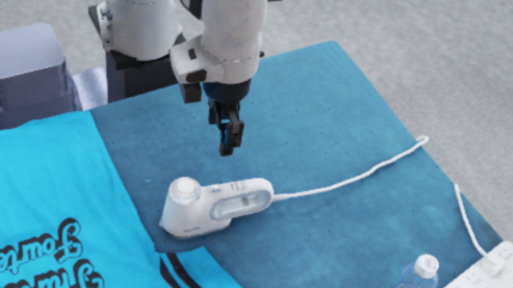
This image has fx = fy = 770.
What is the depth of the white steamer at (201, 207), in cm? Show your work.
Physical size ≈ 18.2 cm
Endpoints: (164, 207), (262, 209)
Size in the image = √((262 − 164)² + (209 − 207)²) = 98 px
Distance = focal length × physical size / size in the image = 770 × 18.2 / 98 = 143.0 cm
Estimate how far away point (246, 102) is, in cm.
161.1
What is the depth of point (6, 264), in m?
1.34
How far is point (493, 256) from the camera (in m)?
1.31
